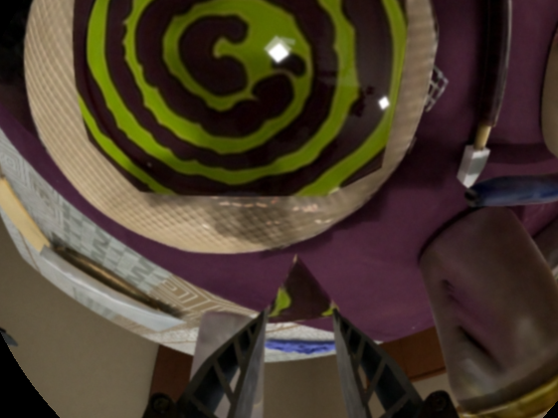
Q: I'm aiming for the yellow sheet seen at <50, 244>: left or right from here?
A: I'm going with left.
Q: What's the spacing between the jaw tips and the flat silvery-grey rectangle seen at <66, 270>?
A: About 11.3 in straight-line.
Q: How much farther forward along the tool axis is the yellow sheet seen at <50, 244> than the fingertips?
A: 2.5 in along the approach axis.
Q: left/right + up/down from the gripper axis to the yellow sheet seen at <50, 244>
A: Go 13.4 in to the left and 1.8 in down.
